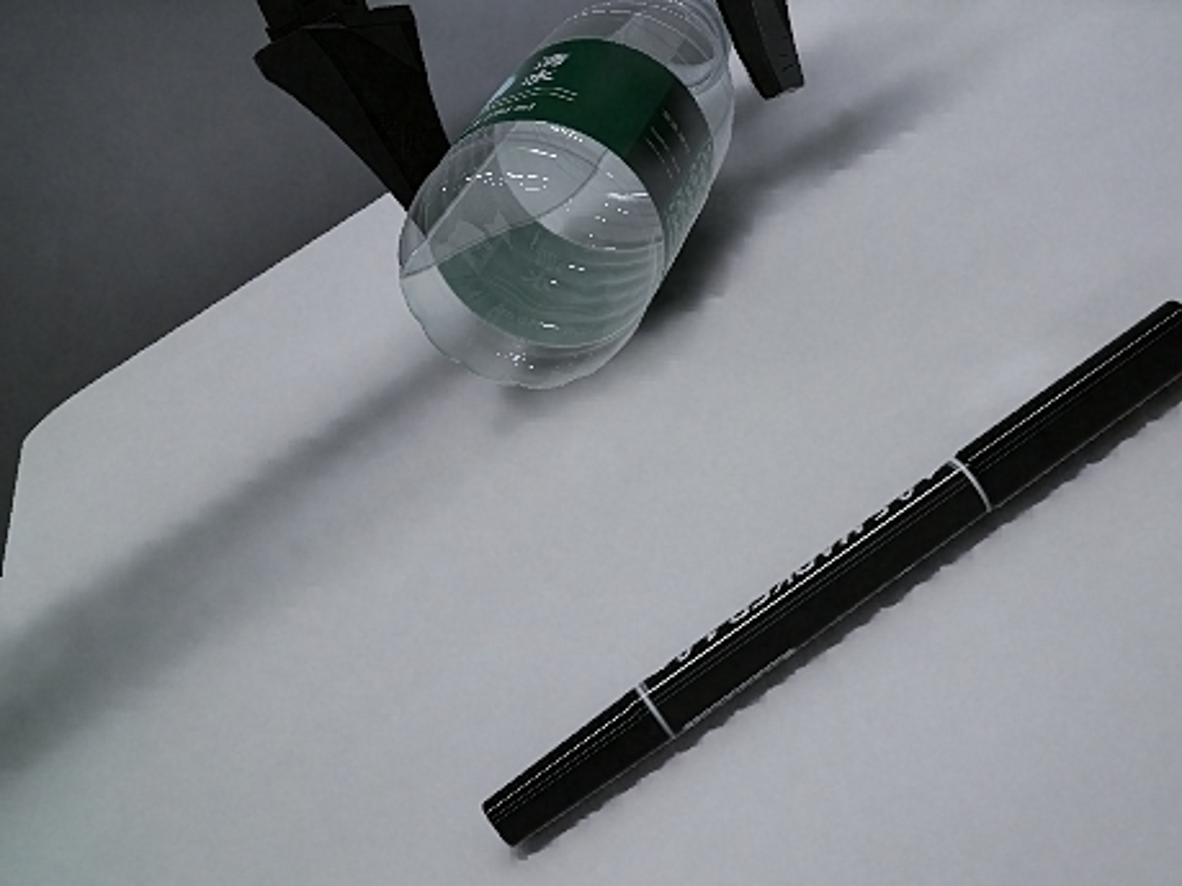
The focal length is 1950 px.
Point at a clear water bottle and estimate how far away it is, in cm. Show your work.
Position in the image: (619, 145)
Opposite edges: (473, 118), (684, 241)
Apparent size = √((684 - 473)² + (241 - 118)²) = 244 px
Physical size ≈ 5.8 cm
Depth = focal length · physical size / apparent size = 1950 · 5.8 / 244 = 46.4 cm
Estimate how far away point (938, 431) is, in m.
0.349
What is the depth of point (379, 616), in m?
0.409
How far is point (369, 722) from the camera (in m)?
0.368
